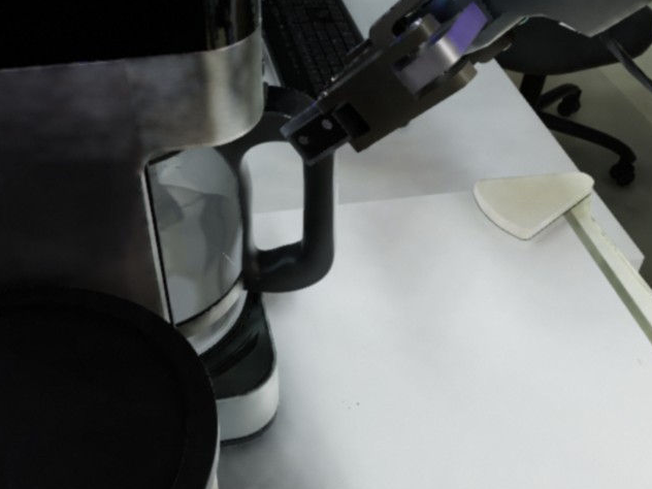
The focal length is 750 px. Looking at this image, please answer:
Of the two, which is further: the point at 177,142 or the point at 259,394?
the point at 259,394

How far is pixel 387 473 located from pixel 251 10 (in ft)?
0.964

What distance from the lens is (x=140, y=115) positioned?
30.8 centimetres

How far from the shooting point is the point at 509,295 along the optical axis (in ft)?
1.915

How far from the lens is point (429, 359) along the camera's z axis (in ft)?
1.751

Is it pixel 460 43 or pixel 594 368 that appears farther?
pixel 594 368

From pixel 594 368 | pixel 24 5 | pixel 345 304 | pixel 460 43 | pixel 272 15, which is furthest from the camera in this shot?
pixel 272 15

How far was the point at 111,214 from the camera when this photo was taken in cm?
33.7

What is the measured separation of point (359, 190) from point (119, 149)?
0.594m

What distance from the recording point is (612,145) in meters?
2.030

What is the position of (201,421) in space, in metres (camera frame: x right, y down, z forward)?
(-0.049, 0.069, 0.295)

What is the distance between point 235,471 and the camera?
0.463 m

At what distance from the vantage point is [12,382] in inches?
12.18

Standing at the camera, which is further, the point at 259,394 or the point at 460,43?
the point at 259,394

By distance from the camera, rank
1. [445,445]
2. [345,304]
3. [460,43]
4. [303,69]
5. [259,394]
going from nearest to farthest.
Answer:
[460,43] → [259,394] → [445,445] → [345,304] → [303,69]

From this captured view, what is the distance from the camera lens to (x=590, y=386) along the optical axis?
0.519m

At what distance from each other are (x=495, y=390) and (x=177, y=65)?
1.071 feet

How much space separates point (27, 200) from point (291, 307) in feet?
0.901

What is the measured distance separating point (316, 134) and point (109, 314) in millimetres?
123

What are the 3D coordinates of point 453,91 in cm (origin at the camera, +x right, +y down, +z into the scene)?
(4.1, -5.0, 24.4)

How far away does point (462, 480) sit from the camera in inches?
18.21

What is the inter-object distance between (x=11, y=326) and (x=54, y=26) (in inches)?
5.32

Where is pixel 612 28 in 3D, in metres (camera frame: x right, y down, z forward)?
(0.669, -0.505, 1.765)
